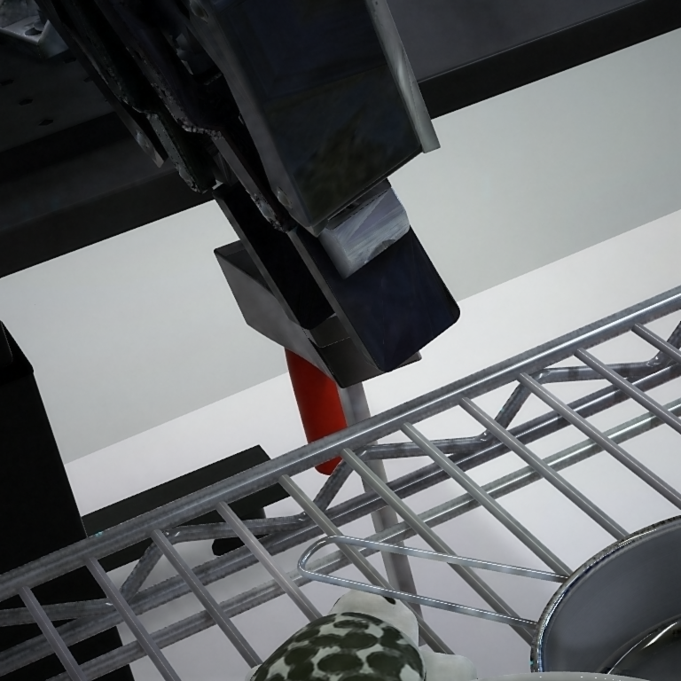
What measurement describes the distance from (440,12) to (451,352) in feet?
4.18

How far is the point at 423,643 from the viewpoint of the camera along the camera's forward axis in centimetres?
81.1

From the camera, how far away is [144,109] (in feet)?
1.46

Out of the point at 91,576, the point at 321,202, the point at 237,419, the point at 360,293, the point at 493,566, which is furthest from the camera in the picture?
the point at 237,419

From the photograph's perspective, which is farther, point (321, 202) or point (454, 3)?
point (454, 3)

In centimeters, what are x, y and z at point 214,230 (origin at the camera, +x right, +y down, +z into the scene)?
(-14.2, -12.4, 239.9)

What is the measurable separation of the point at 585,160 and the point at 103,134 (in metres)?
1.66

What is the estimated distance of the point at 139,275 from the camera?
2.34 m

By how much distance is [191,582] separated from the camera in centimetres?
57.8

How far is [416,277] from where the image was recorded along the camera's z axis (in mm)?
436

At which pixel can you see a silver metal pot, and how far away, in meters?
[603, 619], 0.502 meters

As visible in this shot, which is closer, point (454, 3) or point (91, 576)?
point (454, 3)

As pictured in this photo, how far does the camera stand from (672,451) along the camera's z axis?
184.6 centimetres

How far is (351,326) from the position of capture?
0.43m

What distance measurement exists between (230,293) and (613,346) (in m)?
0.45

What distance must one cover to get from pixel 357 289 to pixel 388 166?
0.126ft

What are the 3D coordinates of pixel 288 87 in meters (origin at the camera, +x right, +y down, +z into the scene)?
(-0.009, -0.045, 0.377)

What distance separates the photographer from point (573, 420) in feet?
2.00
